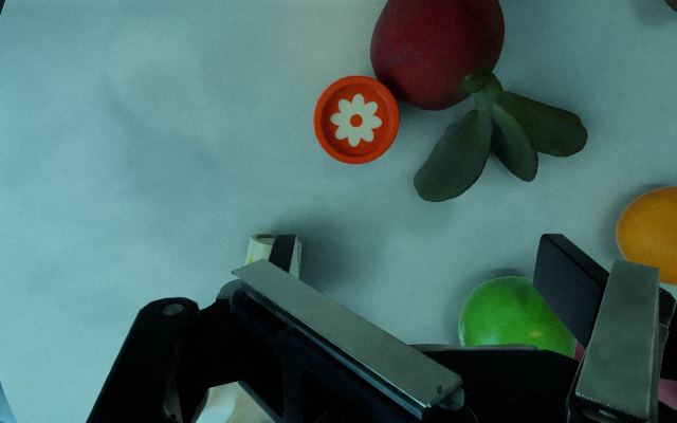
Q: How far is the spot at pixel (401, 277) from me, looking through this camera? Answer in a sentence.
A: It's roughly 362 millimeters from the lens.
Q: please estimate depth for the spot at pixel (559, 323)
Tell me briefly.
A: Close to 296 millimeters.
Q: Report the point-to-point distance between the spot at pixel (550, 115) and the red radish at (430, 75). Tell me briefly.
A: Looks like 113 millimeters.
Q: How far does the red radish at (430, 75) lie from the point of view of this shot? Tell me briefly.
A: Close to 254 millimeters.
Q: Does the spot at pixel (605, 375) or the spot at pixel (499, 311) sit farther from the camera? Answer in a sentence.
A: The spot at pixel (499, 311) is more distant.
